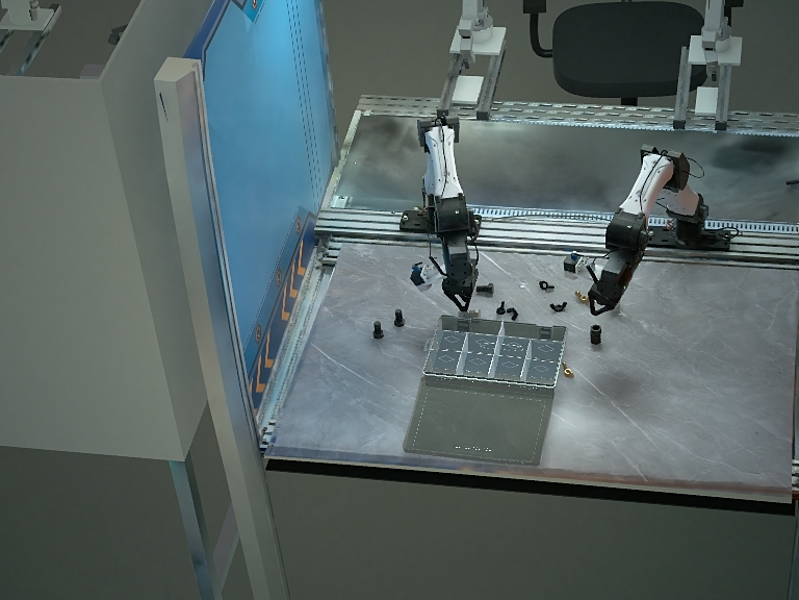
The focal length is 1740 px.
How much is the width of the grey compartment container at (517, 373) in feet? No need to be exact.
Approximately 1 foot.
